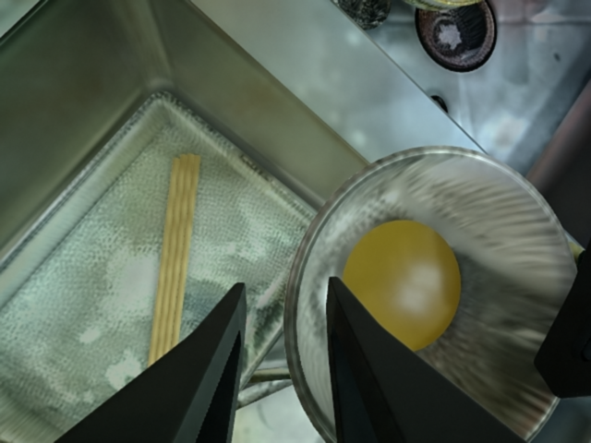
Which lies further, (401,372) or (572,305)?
(572,305)

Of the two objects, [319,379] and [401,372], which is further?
[319,379]

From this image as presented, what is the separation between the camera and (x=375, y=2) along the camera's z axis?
0.403 meters

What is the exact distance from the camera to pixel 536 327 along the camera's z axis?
0.143m

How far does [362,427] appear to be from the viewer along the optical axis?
0.294ft

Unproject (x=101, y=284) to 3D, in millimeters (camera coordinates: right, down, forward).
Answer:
(-179, 58, 325)

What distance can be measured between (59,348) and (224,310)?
1.014 ft

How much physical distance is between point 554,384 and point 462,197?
0.075 metres

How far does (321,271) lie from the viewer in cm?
15.7

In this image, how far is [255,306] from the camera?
0.347 metres

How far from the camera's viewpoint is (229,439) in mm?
94

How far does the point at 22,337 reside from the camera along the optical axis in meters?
0.311

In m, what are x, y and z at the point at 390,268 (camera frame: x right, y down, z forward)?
(0.042, 0.021, 0.158)

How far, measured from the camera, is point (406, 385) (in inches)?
2.32

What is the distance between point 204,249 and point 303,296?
21.6 cm

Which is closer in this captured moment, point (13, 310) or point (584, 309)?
point (584, 309)

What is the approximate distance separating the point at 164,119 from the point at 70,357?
0.768 ft

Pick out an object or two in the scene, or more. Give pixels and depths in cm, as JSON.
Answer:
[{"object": "wooden chopsticks", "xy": [183, 271], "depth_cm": 33.0}]
